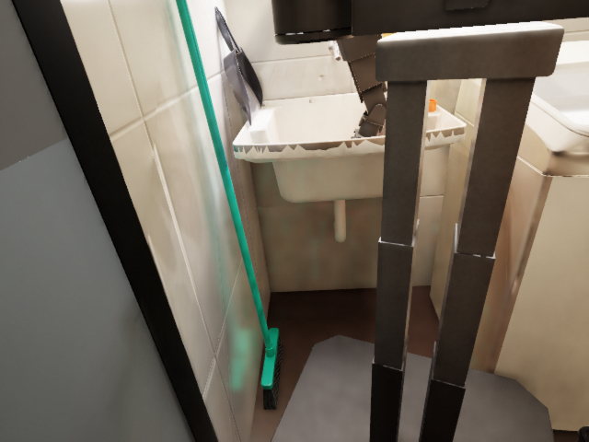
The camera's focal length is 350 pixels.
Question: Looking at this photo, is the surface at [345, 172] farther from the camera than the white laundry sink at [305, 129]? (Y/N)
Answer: N.

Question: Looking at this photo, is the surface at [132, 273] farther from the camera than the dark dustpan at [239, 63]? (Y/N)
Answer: N.

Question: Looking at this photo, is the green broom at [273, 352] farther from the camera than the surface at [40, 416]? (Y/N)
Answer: Y.

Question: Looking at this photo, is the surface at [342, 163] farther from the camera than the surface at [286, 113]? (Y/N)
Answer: N.

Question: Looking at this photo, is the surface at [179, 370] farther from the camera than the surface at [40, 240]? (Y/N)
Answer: Y.

